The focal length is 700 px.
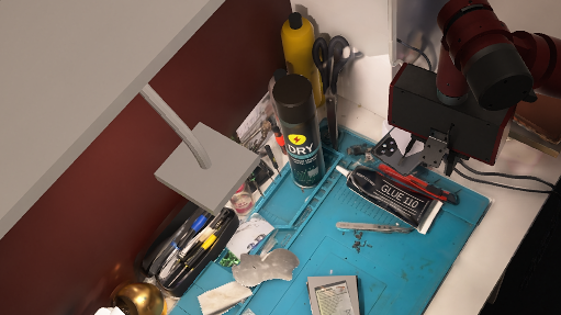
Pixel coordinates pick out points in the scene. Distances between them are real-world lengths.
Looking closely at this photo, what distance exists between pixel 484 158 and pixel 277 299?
359 mm

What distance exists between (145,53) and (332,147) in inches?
23.23

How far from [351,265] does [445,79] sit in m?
0.342

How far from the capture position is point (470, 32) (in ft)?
2.308

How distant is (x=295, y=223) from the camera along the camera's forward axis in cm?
107.5

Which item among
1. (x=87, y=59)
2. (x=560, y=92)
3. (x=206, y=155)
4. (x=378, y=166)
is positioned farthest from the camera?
(x=378, y=166)

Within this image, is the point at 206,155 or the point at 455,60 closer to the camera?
the point at 206,155

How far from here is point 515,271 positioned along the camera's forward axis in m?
1.762

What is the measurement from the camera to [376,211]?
1.070 m

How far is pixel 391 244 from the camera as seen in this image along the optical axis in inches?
40.90

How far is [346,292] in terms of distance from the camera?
990 millimetres

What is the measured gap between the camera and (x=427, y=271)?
1.009m

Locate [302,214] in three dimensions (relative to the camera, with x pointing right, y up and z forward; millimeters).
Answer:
(34, -89, 1084)

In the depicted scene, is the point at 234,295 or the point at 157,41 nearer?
the point at 157,41

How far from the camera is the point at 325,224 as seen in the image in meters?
1.070

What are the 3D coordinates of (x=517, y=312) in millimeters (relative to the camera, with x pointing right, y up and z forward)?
(580, -379, 1709)

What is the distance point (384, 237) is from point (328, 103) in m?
0.225

